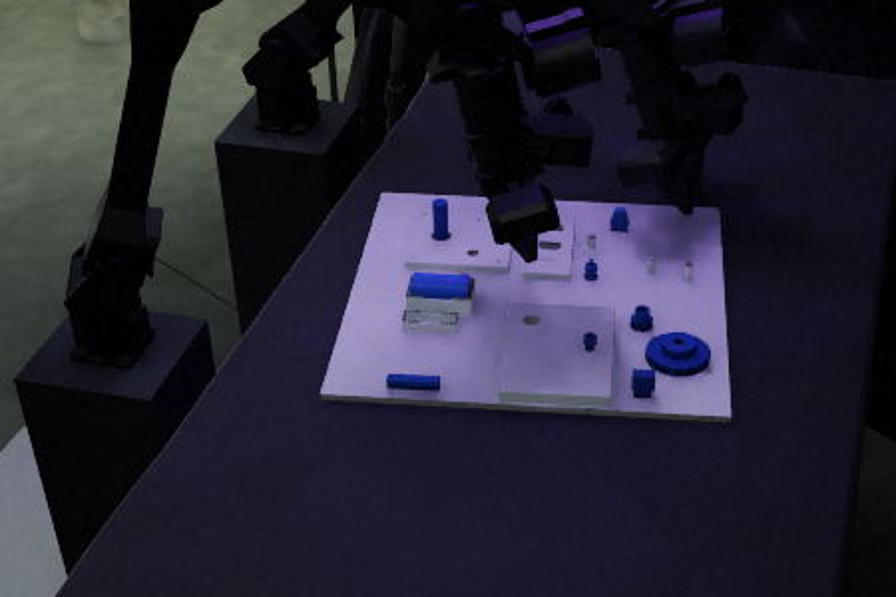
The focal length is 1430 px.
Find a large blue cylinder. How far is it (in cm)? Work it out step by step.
Location: (460, 289)
Edges: (410, 284), (470, 288)
Apparent size = sqrt((470 - 410)^2 + (288 - 284)^2) = 60 px
Real size ≈ 6.1 cm
Depth = focal length * real size / apparent size = 1430 * 6.1 / 60 = 145.4 cm
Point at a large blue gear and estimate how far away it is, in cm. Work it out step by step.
Location: (662, 355)
Edges: (645, 355), (710, 355)
Apparent size = 710 - 645 = 65 px
Real size ≈ 6.3 cm
Depth = focal length * real size / apparent size = 1430 * 6.3 / 65 = 138.6 cm
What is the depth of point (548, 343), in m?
1.381
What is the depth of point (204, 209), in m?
3.081
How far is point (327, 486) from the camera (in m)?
1.248
